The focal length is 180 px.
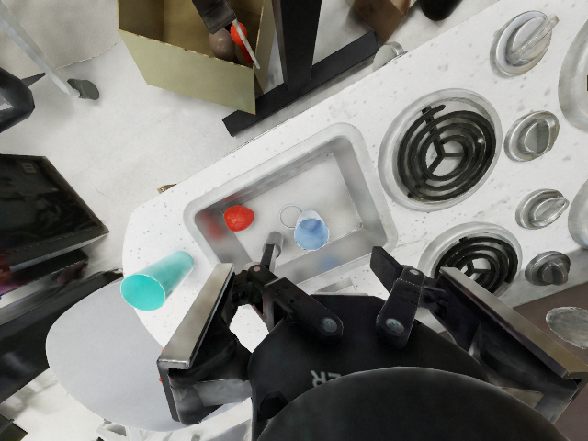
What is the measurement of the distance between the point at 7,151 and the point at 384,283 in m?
1.452

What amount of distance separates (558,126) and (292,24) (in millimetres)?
412

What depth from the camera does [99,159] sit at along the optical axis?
0.749m

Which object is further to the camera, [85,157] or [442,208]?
[85,157]

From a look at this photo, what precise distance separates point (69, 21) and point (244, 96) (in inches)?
27.00

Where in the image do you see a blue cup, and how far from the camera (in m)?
(306, 229), 0.305 m

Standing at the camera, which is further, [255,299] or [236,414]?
[236,414]

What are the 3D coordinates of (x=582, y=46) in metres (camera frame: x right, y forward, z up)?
(0.282, 0.173, 0.170)

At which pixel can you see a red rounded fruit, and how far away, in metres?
(241,215), 0.268 metres

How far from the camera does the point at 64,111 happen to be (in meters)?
0.700

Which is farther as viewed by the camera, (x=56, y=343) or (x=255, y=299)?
(x=56, y=343)

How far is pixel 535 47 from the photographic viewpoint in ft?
0.561

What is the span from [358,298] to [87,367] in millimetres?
722

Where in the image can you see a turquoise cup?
(140, 283)

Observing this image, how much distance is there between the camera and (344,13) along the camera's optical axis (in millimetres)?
608

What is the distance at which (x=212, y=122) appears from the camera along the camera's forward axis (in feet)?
2.317

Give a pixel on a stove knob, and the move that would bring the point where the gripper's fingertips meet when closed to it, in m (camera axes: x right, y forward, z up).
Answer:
(533, 37), offset (0.196, -0.005, 0.195)

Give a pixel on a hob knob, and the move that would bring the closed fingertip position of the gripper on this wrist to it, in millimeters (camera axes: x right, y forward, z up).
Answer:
(540, 211), offset (277, 48, 35)

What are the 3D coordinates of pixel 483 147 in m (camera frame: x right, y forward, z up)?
(0.205, 0.191, 0.079)

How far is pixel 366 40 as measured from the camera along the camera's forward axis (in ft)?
1.904

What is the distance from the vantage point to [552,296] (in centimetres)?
26.1

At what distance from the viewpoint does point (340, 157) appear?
25.4 cm
